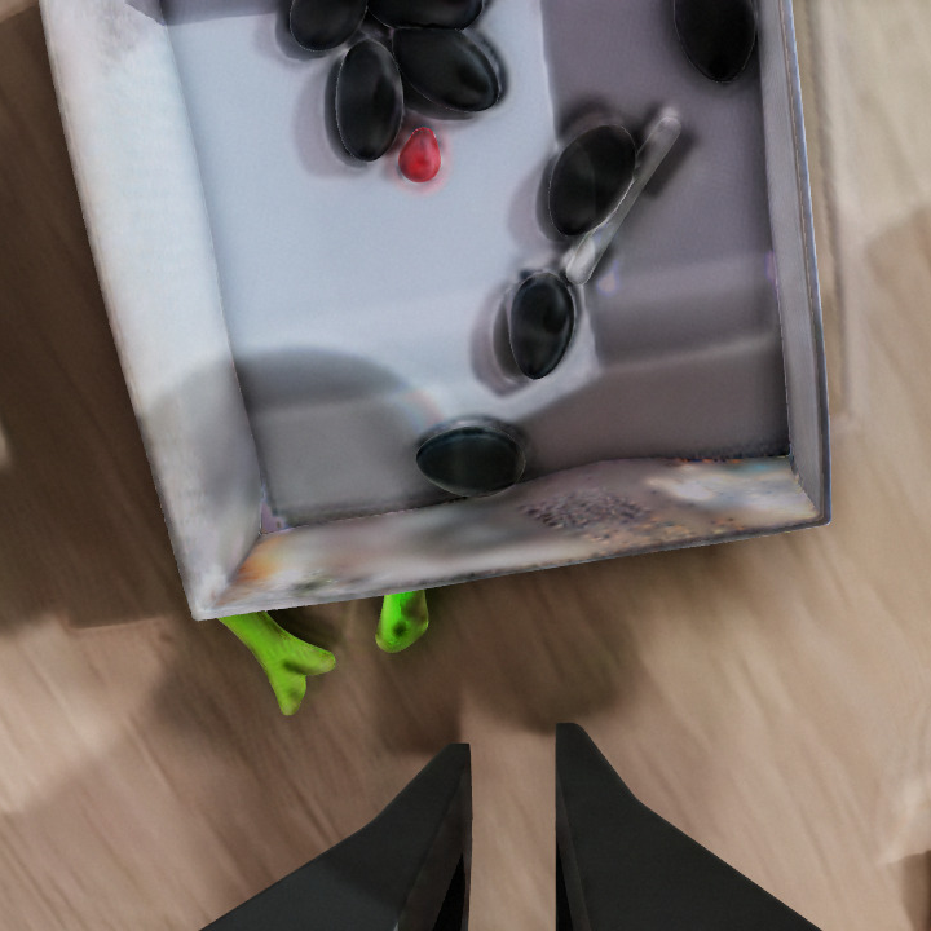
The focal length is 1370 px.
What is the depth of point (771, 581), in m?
0.179
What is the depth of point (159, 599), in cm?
18.0
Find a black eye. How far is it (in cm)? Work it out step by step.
Position in the image: (572, 201)
Edge pixels: (550, 217), (631, 137)
Size in the image = √((631 - 550)² + (217 - 137)²) = 114 px
True size ≈ 1.3 cm
Distance = focal length · true size / size in the image = 1370 · 1.3 / 114 = 15.6 cm
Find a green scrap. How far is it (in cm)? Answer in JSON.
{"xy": [401, 631], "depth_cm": 17.5}
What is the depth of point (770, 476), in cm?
16.6
